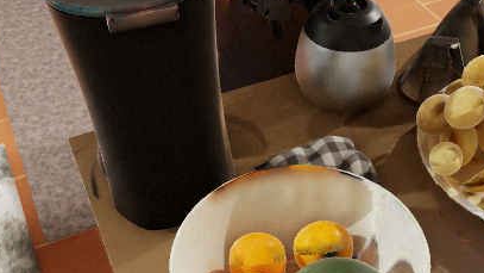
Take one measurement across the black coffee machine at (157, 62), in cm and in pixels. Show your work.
Real size ≈ 14.2 cm
Opposite edges: (81, 88), (216, 42)
Size in pixels = √((216 - 81)² + (88 - 42)²) = 143 px
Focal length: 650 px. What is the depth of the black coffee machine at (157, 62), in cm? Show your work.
Depth = focal length × real size / size in pixels = 650 × 14.2 / 143 = 64.5 cm
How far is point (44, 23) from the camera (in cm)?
241.0
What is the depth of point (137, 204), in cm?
73.7
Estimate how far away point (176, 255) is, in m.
0.625
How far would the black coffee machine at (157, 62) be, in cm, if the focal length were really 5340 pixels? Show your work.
Depth = focal length × real size / size in pixels = 5340 × 14.2 / 143 = 530.3 cm
